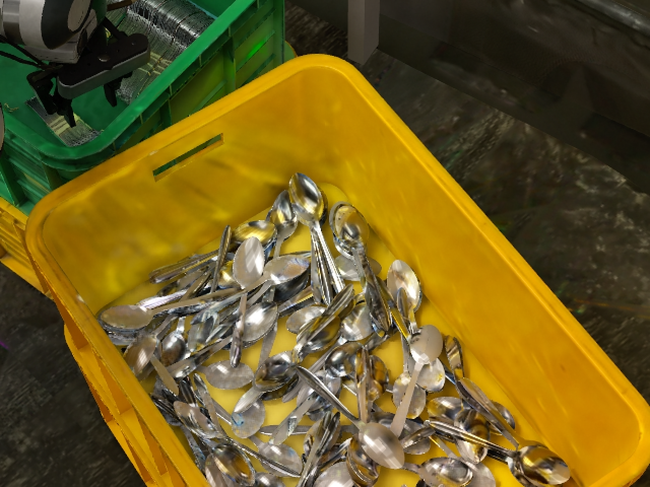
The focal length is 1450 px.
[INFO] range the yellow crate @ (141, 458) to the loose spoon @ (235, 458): 0.4 feet
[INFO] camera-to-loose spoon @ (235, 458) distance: 5.7 feet
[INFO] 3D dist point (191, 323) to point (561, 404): 1.5 feet
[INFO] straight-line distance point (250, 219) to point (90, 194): 1.0 feet
